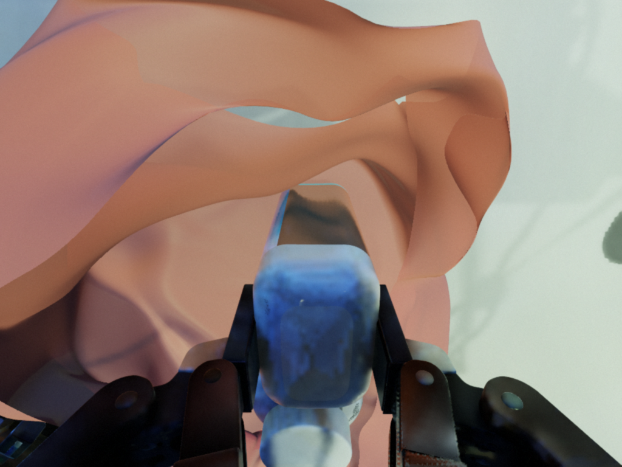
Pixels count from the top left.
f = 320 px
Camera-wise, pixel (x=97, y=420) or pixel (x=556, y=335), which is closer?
Out of pixel (x=97, y=420) and pixel (x=556, y=335), closest to the camera is pixel (x=97, y=420).
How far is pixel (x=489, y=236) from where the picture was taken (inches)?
The z-distance from the camera to pixel (x=489, y=236) is 7.8 inches.
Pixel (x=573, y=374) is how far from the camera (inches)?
Pixel (x=573, y=374) lies at roughly 9.9 inches from the camera.
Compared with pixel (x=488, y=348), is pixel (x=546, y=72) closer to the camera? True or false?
true
